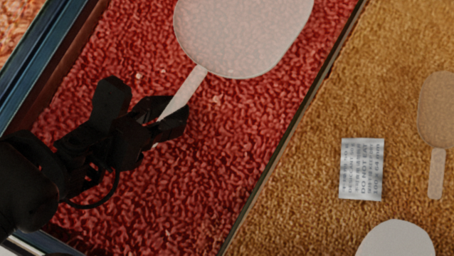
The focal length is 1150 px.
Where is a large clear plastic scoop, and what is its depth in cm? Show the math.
Position in the image: (243, 24)
Endpoints: (175, 4), (267, 71)
Span in the image = sqrt((267 - 175)**2 + (71 - 4)**2) = 114 px
True span ~ 19.0 cm
Distance = focal length * true span / span in the image = 1150 * 19.0 / 114 = 191.7 cm
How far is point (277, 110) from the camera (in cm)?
183.7
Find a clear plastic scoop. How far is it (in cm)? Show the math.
Position in the image: (435, 112)
Endpoints: (435, 199), (447, 71)
Span in the image = sqrt((447 - 435)**2 + (199 - 71)**2) = 129 px
True span ~ 20.5 cm
Distance = focal length * true span / span in the image = 1150 * 20.5 / 129 = 182.8 cm
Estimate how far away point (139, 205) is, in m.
1.804
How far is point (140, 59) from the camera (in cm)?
191.8
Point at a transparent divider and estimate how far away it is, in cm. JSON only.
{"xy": [341, 41], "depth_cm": 181.9}
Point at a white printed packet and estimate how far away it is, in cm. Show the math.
Position in the image: (356, 154)
Endpoints: (359, 199), (363, 137)
Span in the image = sqrt((363 - 359)**2 + (199 - 137)**2) = 62 px
True span ~ 10.0 cm
Distance = focal length * true span / span in the image = 1150 * 10.0 / 62 = 185.5 cm
